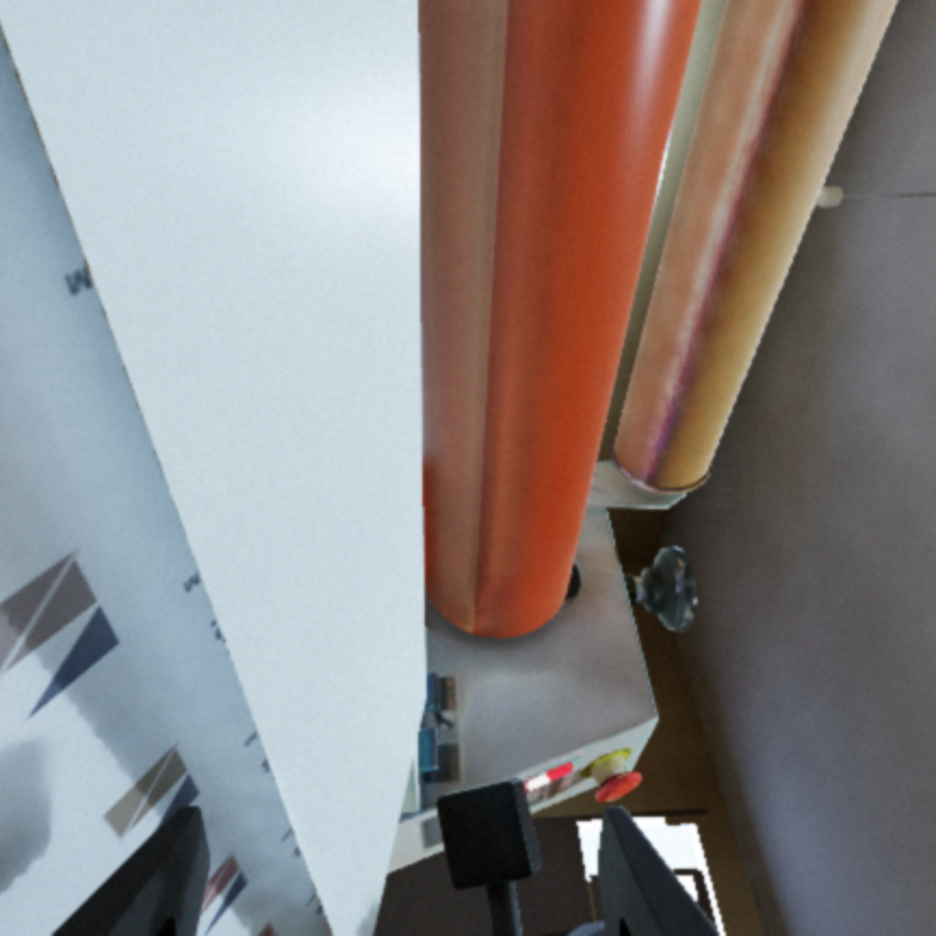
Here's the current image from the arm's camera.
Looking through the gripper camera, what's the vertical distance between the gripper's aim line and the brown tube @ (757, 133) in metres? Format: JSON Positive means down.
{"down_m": -0.104}
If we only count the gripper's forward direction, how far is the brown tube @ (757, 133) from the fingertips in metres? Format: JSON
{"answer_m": 0.376}
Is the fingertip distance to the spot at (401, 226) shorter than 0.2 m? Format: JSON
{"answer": true}
